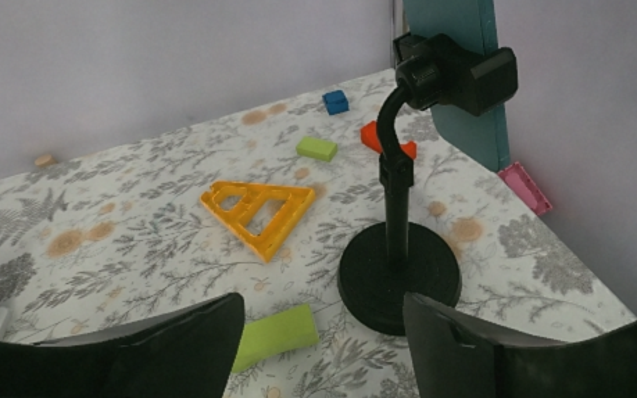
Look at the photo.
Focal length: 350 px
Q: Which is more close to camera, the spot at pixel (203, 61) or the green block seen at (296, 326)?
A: the green block seen at (296, 326)
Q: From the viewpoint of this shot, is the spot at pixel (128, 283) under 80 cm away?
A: yes
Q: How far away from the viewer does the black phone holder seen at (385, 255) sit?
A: 32.0 cm
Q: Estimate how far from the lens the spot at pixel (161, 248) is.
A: 40.2 cm
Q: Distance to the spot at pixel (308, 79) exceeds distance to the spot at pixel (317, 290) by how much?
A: 24.9 cm
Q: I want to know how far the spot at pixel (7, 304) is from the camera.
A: 38.8 cm
